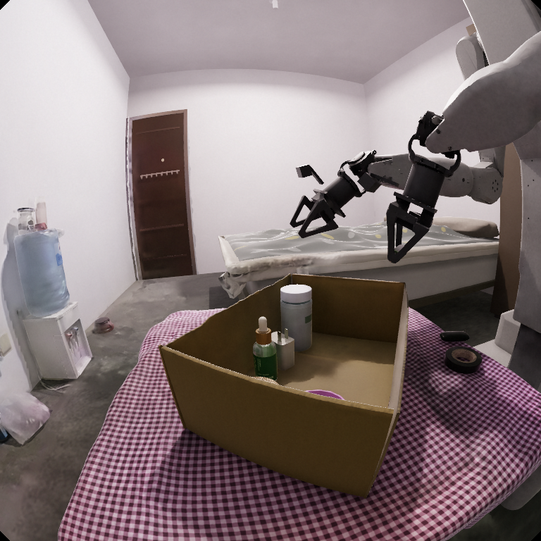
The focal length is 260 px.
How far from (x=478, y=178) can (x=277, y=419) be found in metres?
0.750

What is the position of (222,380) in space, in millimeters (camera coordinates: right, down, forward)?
(-36, 84, 184)

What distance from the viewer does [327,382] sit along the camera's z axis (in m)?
0.317

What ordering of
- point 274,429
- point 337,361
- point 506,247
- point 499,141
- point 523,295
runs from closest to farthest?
point 274,429, point 499,141, point 337,361, point 523,295, point 506,247

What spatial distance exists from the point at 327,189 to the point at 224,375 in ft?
1.514

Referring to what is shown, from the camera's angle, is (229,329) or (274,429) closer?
(274,429)

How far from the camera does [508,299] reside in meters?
1.135

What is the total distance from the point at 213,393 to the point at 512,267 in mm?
1790

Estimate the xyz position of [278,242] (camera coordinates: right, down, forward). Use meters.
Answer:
(0.039, -0.134, 1.245)

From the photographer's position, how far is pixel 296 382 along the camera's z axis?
12.73 inches

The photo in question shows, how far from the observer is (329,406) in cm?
14.3

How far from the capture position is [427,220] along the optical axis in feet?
1.124

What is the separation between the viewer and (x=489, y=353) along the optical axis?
1.924 ft

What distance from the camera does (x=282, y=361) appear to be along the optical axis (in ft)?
1.138

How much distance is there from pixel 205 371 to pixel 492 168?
84.9 cm

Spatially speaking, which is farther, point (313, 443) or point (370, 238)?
point (370, 238)

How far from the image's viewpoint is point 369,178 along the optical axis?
37.9cm
